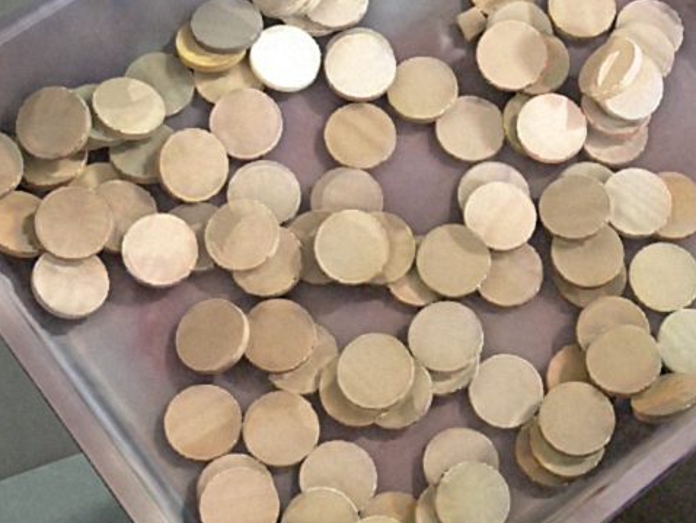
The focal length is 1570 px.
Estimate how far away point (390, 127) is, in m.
0.76
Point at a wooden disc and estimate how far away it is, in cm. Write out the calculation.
Position in the image: (207, 325)
Opposite edges: (189, 367), (235, 305)
Size in pixels = sqrt((235 - 189)**2 + (367 - 305)**2) = 77 px
Physical size ~ 3.5 cm
Depth = focal length * physical size / size in pixels = 1570 * 3.5 / 77 = 71.4 cm
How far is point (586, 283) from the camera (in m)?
0.74
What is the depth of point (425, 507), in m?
0.69
